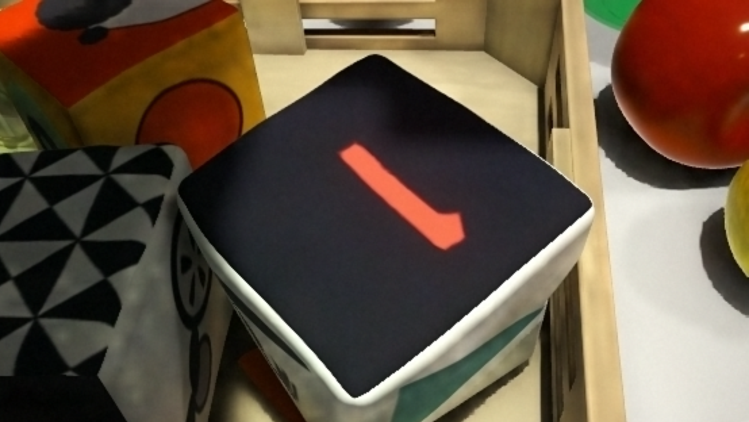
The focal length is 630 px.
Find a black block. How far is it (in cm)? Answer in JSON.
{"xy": [449, 219], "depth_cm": 15.1}
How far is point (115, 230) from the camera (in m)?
0.17
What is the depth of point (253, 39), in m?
0.35
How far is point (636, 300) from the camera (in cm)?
22.9
